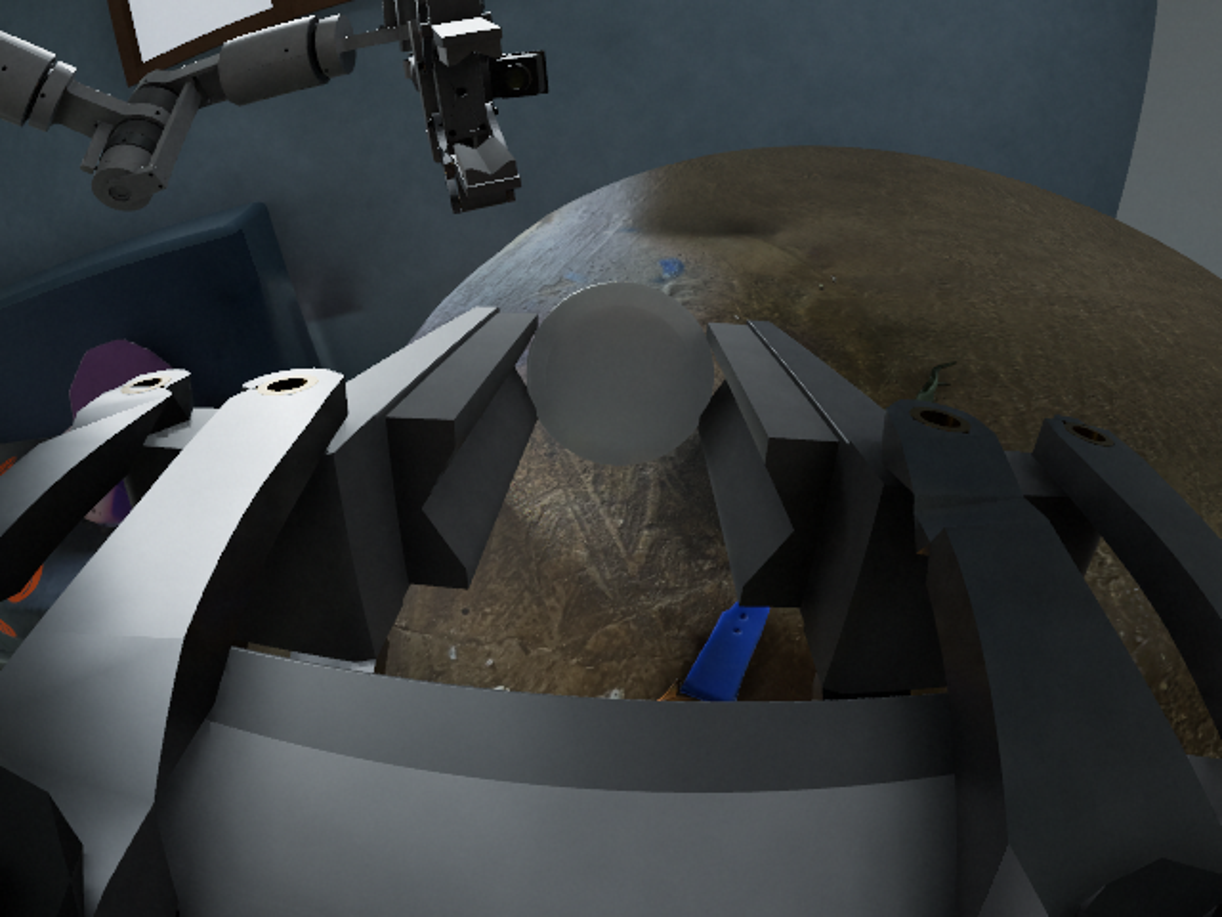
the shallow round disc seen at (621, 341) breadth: 4 cm
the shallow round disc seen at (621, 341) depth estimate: 11 cm
